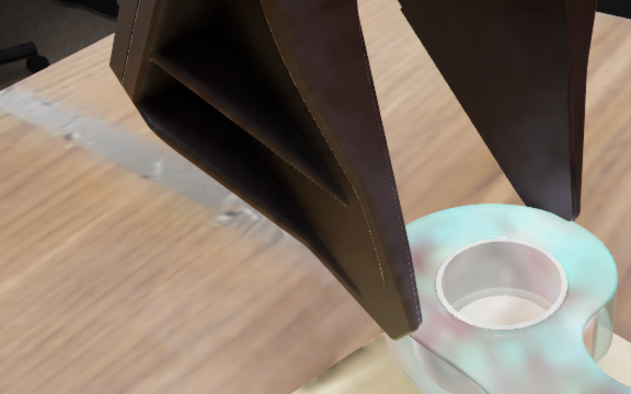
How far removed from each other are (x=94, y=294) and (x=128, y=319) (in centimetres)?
1.7

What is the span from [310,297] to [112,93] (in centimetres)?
15.8

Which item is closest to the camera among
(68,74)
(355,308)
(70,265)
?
(355,308)

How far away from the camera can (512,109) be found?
0.197m

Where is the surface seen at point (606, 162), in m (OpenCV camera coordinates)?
(0.107, -0.013, 0.305)

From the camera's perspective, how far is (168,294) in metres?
0.256

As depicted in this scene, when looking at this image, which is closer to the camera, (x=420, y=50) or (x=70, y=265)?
(x=70, y=265)

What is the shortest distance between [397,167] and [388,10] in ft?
0.462

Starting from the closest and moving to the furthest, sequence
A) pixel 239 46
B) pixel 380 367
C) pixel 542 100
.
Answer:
pixel 239 46
pixel 542 100
pixel 380 367

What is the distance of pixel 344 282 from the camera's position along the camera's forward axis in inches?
7.15

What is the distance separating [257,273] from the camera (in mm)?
263

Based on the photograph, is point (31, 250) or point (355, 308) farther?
point (31, 250)

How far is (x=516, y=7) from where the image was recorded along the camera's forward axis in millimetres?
183

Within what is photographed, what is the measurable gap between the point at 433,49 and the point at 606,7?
1513 millimetres

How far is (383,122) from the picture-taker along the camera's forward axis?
33.4cm

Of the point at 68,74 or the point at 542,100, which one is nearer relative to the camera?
the point at 542,100

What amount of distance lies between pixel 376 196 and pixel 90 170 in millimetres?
187

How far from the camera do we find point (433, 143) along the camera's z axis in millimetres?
319

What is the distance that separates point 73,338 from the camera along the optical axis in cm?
24.2

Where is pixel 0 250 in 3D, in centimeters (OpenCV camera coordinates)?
(-10.6, 1.8, 27.7)

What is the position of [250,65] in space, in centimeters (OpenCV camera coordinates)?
(-1.3, -2.7, 16.7)

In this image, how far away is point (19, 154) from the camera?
12.74 inches
